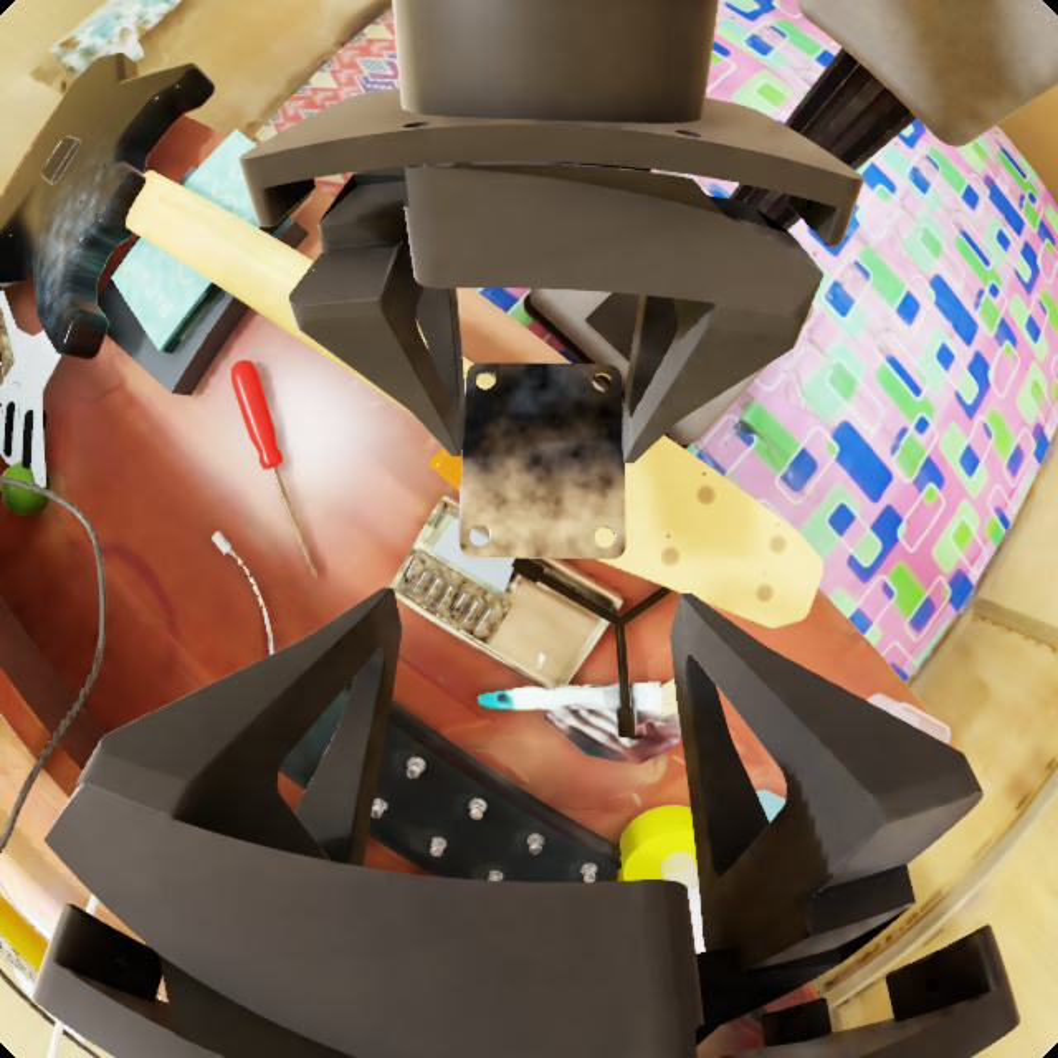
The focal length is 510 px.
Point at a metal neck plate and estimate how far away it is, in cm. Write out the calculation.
Location: (571, 485)
Opposite edges: (542, 363), (542, 558)
Size in the image = 558 - 363 = 195 px
Physical size ≈ 6.4 cm
Distance = focal length · physical size / size in the image = 510 · 6.4 / 195 = 16.7 cm
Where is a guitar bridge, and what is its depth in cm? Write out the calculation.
Location: (448, 595)
Opposite edges: (408, 569), (497, 623)
Size in the image = √((497 - 408)² + (623 - 569)²) = 104 px
Physical size ≈ 7.8 cm
Distance = focal length · physical size / size in the image = 510 · 7.8 / 104 = 38.2 cm
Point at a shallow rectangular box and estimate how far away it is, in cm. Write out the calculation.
Location: (546, 652)
Opposite edges: (415, 541), (586, 655)
Size in the image = √((586 - 415)² + (655 - 541)²) = 206 px
Physical size ≈ 15.8 cm
Distance = focal length · physical size / size in the image = 510 · 15.8 / 206 = 39.1 cm
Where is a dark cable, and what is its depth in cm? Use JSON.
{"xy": [57, 736], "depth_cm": 14.0}
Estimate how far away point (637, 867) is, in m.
0.376
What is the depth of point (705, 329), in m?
0.082
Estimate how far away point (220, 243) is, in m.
0.264
